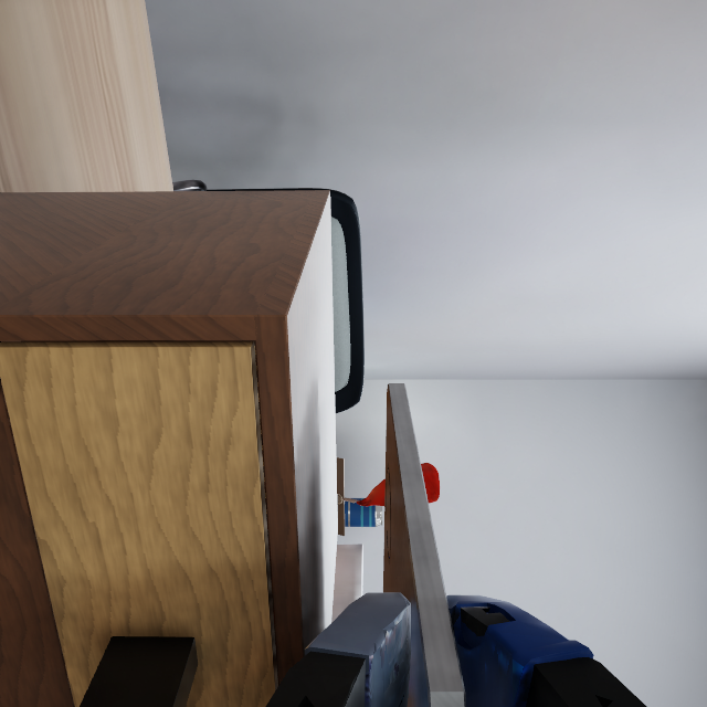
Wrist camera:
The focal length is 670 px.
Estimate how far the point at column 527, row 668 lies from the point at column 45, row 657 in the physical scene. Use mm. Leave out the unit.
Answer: 112
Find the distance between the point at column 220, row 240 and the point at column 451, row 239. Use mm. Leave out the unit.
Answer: 1322
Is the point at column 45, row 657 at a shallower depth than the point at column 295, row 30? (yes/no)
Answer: yes
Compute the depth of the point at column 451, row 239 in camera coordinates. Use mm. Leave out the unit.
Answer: 1454
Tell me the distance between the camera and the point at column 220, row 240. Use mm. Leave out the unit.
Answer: 173
